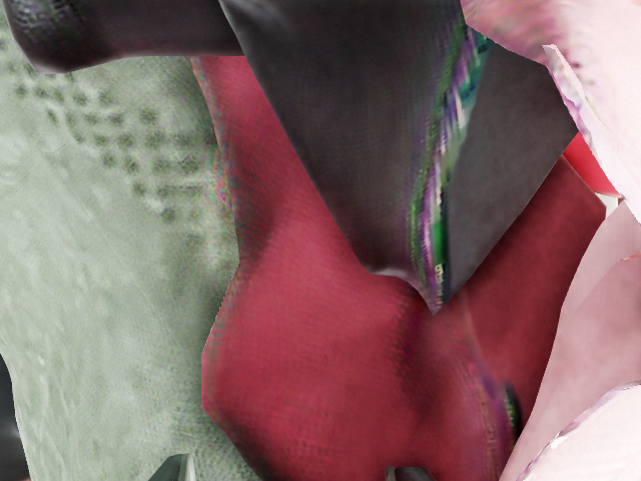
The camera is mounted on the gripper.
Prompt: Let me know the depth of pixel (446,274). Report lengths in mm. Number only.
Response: 92

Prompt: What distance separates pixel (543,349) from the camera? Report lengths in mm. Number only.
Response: 97

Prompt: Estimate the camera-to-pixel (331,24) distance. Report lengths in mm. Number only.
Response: 65

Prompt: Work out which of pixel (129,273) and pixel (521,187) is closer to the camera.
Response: pixel (521,187)

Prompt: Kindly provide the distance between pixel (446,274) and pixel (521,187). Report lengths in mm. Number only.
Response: 16

